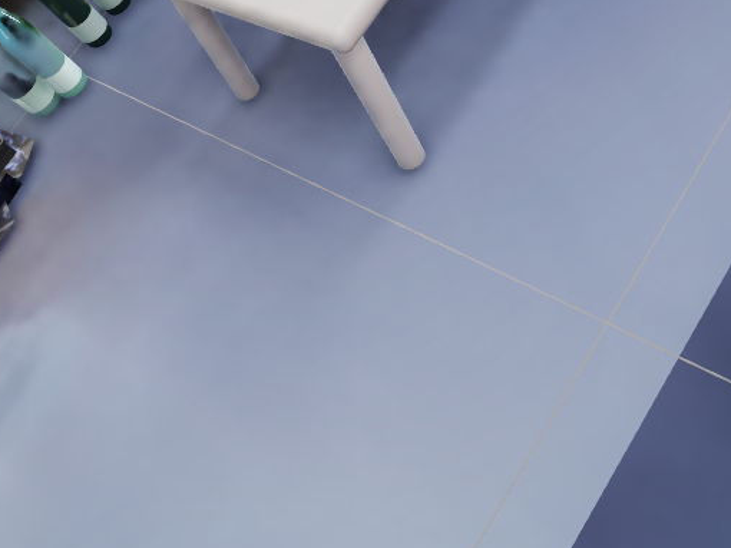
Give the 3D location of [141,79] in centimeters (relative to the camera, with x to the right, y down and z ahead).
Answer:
(-27.7, -24.0, 91.5)

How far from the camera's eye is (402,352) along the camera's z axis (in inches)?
24.38

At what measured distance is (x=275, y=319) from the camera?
0.686m

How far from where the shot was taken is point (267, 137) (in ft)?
2.591

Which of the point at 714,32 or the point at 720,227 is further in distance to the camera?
the point at 714,32

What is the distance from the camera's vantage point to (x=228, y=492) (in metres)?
0.629

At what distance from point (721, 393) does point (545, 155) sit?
25.9cm

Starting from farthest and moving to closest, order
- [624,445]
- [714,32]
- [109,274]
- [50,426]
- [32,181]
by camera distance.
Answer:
[32,181], [109,274], [50,426], [714,32], [624,445]

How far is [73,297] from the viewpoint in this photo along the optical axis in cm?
80.3

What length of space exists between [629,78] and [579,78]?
4.6cm

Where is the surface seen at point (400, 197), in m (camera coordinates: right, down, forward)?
(0.034, -0.073, 0.688)

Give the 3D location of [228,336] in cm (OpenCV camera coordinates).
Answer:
(-13.1, 6.1, 69.9)

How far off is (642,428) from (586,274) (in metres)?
0.133

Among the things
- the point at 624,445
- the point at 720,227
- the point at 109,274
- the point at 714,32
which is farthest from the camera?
the point at 109,274

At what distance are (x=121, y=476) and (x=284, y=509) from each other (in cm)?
17.8

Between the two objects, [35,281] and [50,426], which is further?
[35,281]

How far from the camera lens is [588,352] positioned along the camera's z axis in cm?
55.5

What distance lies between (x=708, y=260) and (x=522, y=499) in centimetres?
23.7

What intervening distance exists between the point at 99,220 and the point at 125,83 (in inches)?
7.72

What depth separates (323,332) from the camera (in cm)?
65.9

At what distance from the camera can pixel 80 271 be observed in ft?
2.674

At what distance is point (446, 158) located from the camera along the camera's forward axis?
2.249 ft

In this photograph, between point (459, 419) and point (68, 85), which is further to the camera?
point (68, 85)
